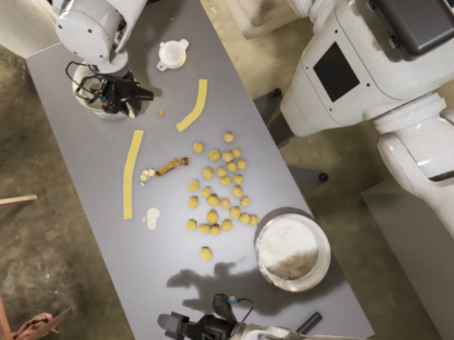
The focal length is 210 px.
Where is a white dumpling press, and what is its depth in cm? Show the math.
Pixel: (173, 52)
Edge pixels: (170, 68), (174, 41)
Size in the image = sqrt((174 - 170)**2 + (68 - 41)**2) = 27 px
Real size ~ 9.4 cm
Distance = focal length * real size / size in the image = 210 * 9.4 / 27 = 73.1 cm
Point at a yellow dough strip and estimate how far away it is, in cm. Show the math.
Pixel: (200, 99)
Edge pixels: (182, 130), (207, 82)
Size in the image = sqrt((207 - 182)**2 + (130 - 82)**2) = 54 px
Real size ~ 18.6 cm
Distance = focal length * real size / size in the image = 210 * 18.6 / 54 = 72.3 cm
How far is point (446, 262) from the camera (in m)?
1.176
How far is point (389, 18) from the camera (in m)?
0.255
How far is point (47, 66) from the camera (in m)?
0.723
